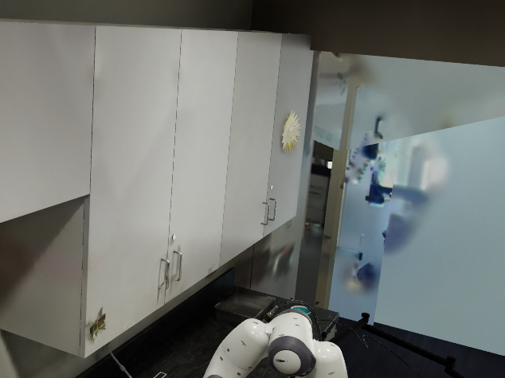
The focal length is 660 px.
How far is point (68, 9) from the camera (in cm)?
203.9
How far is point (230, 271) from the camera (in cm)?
354.1
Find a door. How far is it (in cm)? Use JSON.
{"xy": [204, 88], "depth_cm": 223.5}
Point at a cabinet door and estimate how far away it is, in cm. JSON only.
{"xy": [128, 57], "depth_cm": 180.0}
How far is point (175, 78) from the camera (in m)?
2.049
